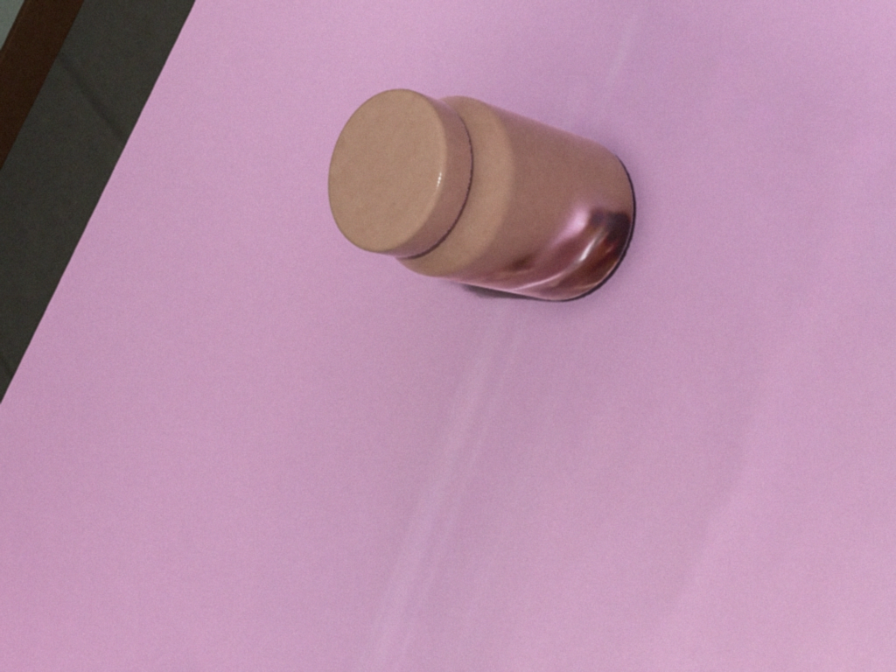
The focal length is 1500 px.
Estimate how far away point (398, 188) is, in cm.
46.7
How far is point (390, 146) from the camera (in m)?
0.47
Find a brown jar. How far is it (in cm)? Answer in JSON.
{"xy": [434, 193], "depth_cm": 45.6}
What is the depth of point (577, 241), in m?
0.50
